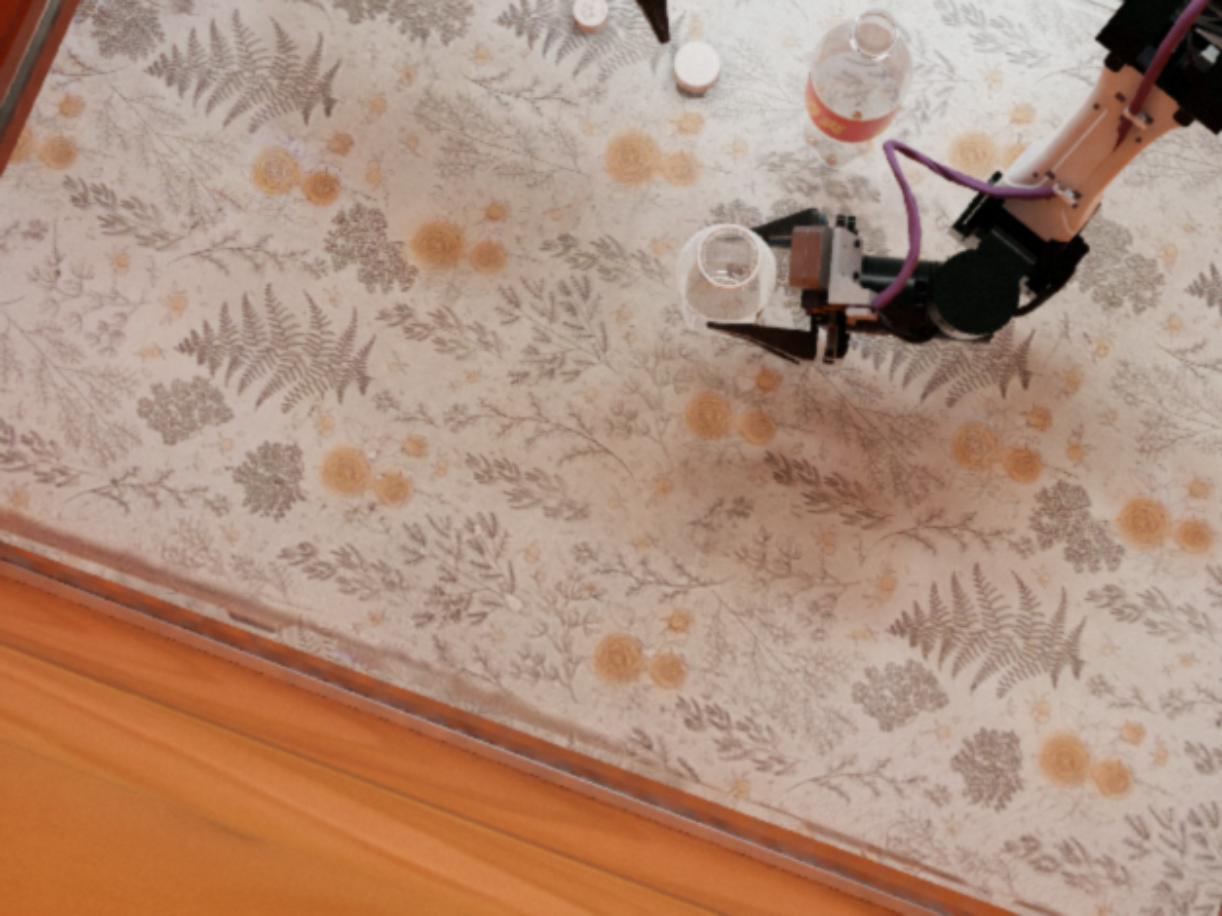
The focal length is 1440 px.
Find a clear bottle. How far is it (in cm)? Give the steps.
Pixel: (725, 287)
Endpoints: (676, 280), (775, 280)
Apparent span = 775 - 676 = 99 px
True span: about 6.8 cm
Depth = focal length * true span / apparent span = 1440 * 6.8 / 99 = 98.9 cm
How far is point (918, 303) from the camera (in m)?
1.013
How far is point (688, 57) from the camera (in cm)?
116.5
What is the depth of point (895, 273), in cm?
101.1
